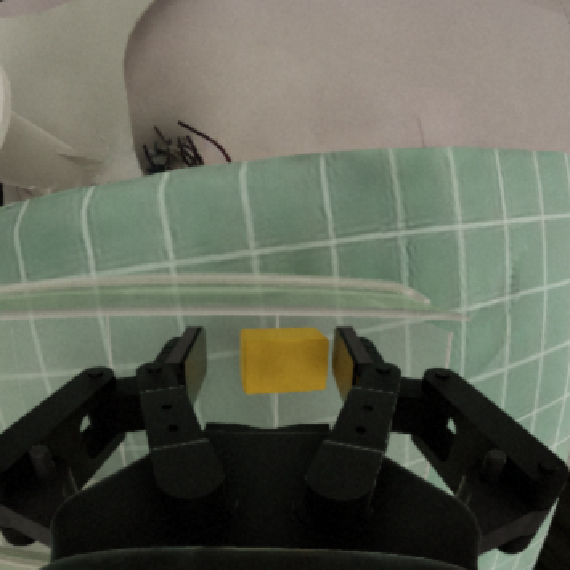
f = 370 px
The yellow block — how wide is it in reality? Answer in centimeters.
Close to 3.6 cm.

